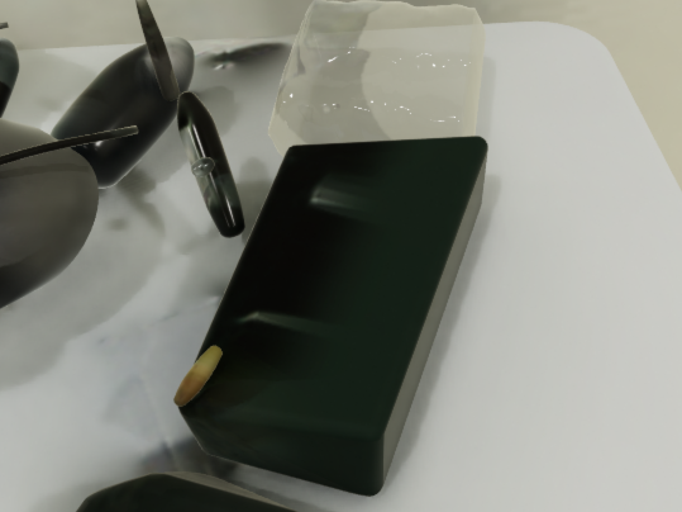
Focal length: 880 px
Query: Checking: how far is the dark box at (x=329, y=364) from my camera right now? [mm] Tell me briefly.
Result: Somewhere near 225 mm.
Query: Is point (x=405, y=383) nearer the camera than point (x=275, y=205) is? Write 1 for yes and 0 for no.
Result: 1
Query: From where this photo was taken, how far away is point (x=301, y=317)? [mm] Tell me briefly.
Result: I'd estimate 236 mm.
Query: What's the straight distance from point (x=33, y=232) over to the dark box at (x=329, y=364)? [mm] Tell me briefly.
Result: About 87 mm, straight-line.
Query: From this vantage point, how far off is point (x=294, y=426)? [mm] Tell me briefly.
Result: I'd estimate 214 mm.
